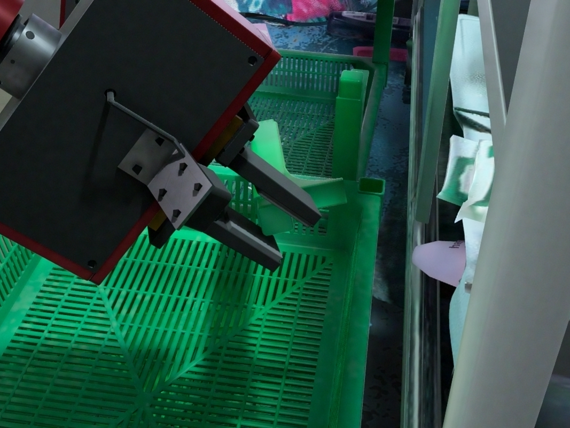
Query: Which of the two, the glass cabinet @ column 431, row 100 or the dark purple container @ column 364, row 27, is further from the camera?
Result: The dark purple container.
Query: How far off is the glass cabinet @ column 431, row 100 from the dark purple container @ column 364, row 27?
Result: 643 millimeters.
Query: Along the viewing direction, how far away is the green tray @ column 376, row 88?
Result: 976 millimeters.
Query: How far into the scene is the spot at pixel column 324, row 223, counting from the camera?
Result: 655 millimeters.
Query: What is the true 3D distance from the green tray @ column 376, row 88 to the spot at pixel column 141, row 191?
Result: 642 millimeters.
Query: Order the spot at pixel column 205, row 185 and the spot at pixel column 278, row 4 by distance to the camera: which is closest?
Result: The spot at pixel column 205, row 185.
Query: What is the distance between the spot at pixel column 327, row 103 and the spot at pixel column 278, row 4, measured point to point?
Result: 264 millimeters.
